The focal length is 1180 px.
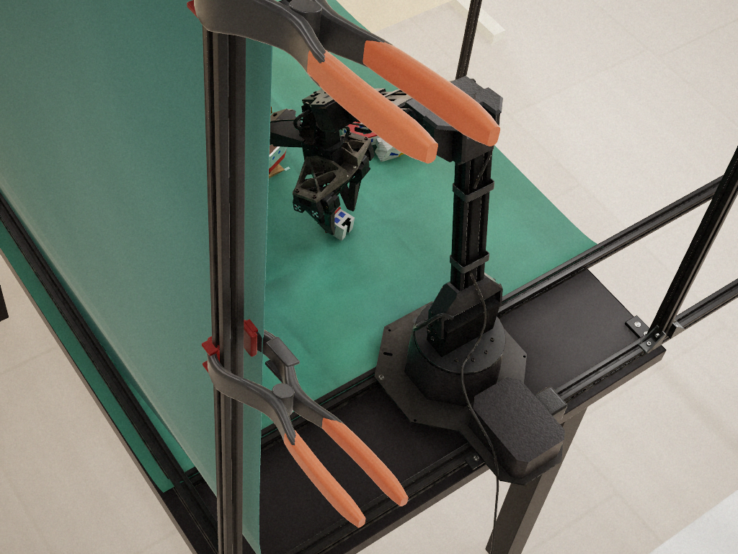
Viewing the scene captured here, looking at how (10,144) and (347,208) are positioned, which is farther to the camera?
(347,208)

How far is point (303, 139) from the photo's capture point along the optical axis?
168.5 centimetres

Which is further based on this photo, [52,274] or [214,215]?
[52,274]

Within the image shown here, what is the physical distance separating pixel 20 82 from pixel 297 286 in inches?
21.41

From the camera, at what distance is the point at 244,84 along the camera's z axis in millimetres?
749

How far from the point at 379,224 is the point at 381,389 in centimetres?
29.5

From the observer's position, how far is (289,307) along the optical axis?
1701 millimetres

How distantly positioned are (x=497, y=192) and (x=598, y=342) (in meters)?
0.306

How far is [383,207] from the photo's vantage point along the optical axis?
1.832 metres

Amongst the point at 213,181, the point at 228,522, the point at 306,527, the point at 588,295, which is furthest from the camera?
the point at 588,295

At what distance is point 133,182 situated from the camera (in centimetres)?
111.6

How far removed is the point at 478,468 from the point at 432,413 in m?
0.095

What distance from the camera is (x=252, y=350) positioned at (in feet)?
3.322

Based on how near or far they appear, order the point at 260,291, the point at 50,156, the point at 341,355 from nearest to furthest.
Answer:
the point at 260,291 → the point at 50,156 → the point at 341,355

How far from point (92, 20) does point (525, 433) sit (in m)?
0.796

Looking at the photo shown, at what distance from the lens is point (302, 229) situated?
1791 millimetres

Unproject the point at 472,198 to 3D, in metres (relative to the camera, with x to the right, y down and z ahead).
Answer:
(0.120, -0.091, 1.375)

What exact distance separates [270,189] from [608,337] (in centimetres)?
56.1

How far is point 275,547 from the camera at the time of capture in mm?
1477

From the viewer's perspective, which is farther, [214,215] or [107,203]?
[107,203]

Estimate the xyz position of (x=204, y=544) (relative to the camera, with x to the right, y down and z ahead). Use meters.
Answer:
(-0.205, 0.333, 1.472)

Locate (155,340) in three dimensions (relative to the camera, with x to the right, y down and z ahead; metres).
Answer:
(-0.237, 0.070, 1.312)

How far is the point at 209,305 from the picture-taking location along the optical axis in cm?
108.6
